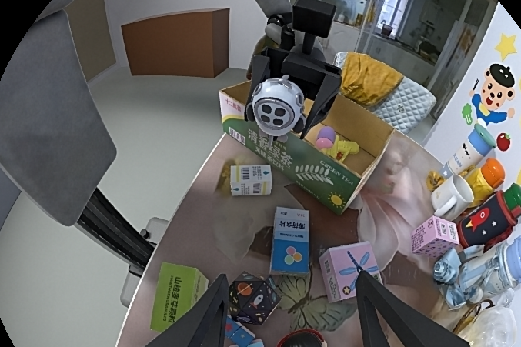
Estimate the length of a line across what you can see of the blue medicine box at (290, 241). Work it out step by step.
Physical size ≈ 5.1 cm
Endpoints: (272, 240), (308, 243)
Apparent size = sqrt((308 - 272)^2 + (243 - 240)^2) = 36 px
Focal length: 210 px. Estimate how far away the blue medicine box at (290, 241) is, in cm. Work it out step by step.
Distance from the camera = focal length * physical size / apparent size = 210 * 5.1 / 36 = 29.8 cm
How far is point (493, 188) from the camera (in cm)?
28.7
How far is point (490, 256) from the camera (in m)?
0.222
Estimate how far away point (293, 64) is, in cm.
19.9
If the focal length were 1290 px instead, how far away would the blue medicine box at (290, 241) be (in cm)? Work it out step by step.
Distance from the camera = focal length * physical size / apparent size = 1290 * 5.1 / 36 = 182.7 cm
